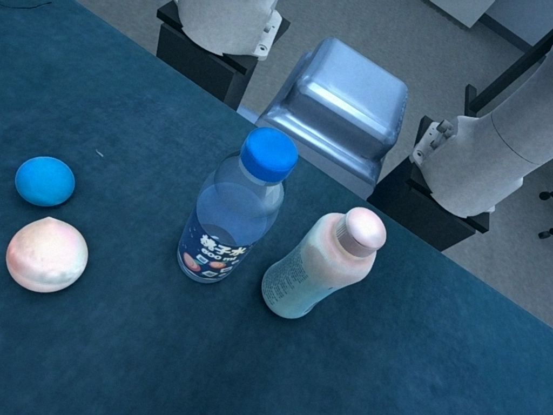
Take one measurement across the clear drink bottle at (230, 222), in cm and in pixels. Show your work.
Real span ≈ 6.2 cm
Opposite edges: (196, 202), (258, 240)
Span in the image = √((258 - 196)² + (240 - 202)²) = 73 px
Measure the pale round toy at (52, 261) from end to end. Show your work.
Real span ≈ 6.1 cm
Opposite edges: (20, 229), (73, 282)
Span in the image = √((73 - 20)² + (282 - 229)²) = 75 px
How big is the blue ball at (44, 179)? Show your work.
Real span ≈ 4.9 cm
Opposite edges: (44, 156), (44, 206)
Span in the image = 206 - 156 = 50 px
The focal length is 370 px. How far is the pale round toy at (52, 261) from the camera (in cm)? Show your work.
Depth = focal length × real span / span in the image = 370 × 6.1 / 75 = 30.1 cm
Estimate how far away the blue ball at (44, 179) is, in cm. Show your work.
Depth = focal length × real span / span in the image = 370 × 4.9 / 50 = 36.3 cm
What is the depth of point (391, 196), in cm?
70.0
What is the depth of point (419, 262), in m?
0.551
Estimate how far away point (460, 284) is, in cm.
56.2
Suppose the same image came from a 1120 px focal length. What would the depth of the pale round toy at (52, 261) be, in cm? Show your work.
Depth = focal length × real span / span in the image = 1120 × 6.1 / 75 = 91.1 cm
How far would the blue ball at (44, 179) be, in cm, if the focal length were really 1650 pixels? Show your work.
Depth = focal length × real span / span in the image = 1650 × 4.9 / 50 = 161.7 cm
